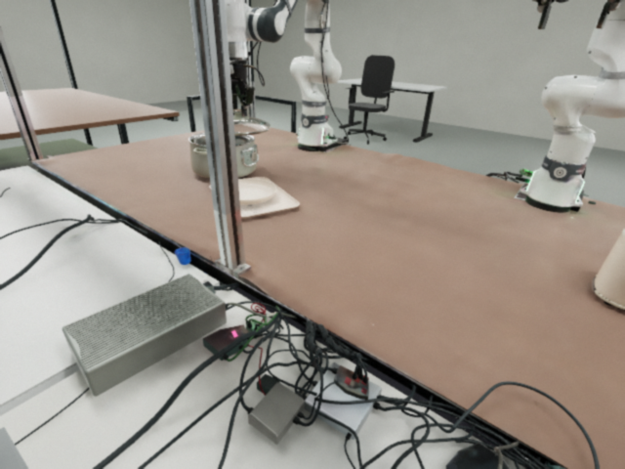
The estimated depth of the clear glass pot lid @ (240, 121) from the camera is one hundred twenty-three centimetres.
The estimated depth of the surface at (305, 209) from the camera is one hundred eleven centimetres.
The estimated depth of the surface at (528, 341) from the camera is sixty-four centimetres.
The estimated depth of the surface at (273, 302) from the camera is seventy-three centimetres.
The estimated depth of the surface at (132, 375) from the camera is fifty-six centimetres.
